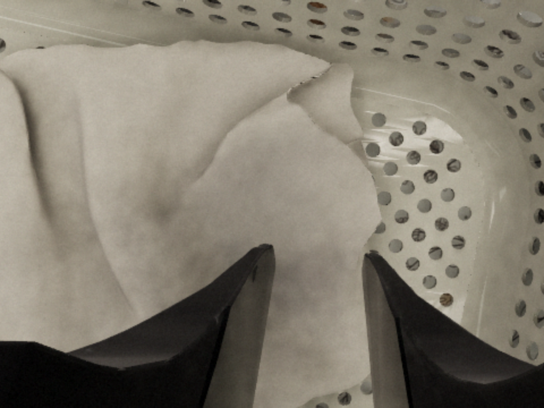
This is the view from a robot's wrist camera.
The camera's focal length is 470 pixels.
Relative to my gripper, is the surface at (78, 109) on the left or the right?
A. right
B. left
B
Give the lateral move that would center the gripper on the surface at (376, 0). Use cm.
right by 1.6 cm
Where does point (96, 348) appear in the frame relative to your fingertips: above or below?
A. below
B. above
A
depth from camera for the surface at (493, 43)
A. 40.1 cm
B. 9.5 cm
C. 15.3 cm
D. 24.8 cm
C
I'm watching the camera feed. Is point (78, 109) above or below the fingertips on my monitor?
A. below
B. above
B
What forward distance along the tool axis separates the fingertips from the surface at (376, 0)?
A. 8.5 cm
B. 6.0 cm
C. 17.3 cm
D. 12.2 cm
B
